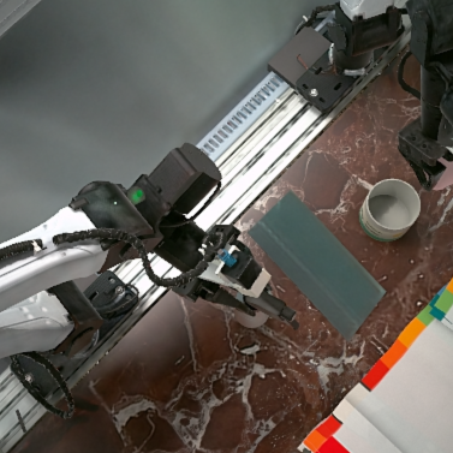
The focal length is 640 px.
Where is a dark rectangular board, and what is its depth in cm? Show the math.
Position in the image: (326, 269)
Endpoints: (269, 211), (367, 317)
Size in the image = sqrt((367 - 269)^2 + (317 - 211)^2) = 144 px
Actual size ≈ 21.8 cm
Depth = focal length * actual size / size in the image = 640 * 21.8 / 144 = 96.9 cm
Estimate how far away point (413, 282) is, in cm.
96.6
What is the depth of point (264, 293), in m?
0.770
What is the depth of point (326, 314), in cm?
95.3
